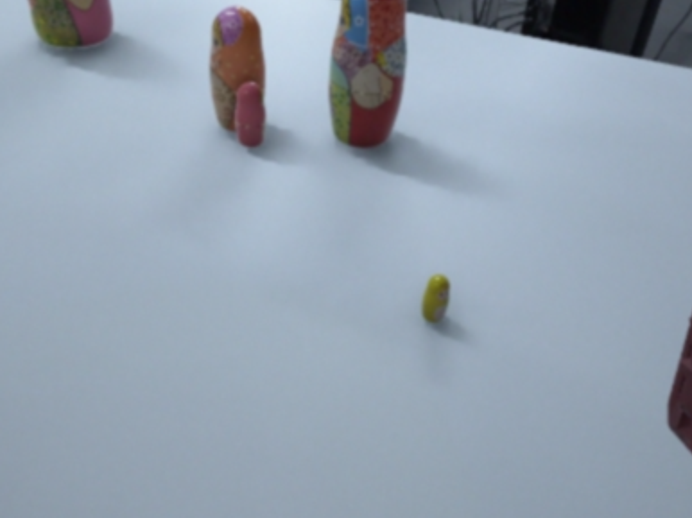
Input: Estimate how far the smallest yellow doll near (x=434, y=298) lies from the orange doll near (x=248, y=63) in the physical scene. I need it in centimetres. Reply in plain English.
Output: The orange doll near (x=248, y=63) and the smallest yellow doll near (x=434, y=298) are 23.5 centimetres apart.
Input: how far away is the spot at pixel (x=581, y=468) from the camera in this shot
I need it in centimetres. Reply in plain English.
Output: In this image, the depth of the spot at pixel (x=581, y=468) is roughly 30.0 centimetres.
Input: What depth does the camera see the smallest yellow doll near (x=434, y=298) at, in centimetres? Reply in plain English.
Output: The distance between the lens and the smallest yellow doll near (x=434, y=298) is 35.1 centimetres.
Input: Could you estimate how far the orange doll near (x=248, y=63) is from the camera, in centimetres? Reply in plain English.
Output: The orange doll near (x=248, y=63) lies at roughly 47.4 centimetres from the camera.
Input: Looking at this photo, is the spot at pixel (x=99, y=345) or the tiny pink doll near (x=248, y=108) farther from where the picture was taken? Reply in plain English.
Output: Comparing how far the spot at pixel (x=99, y=345) and the tiny pink doll near (x=248, y=108) are from the camera, the farther is the tiny pink doll near (x=248, y=108).
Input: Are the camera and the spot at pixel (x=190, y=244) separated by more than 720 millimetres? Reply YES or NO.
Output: NO
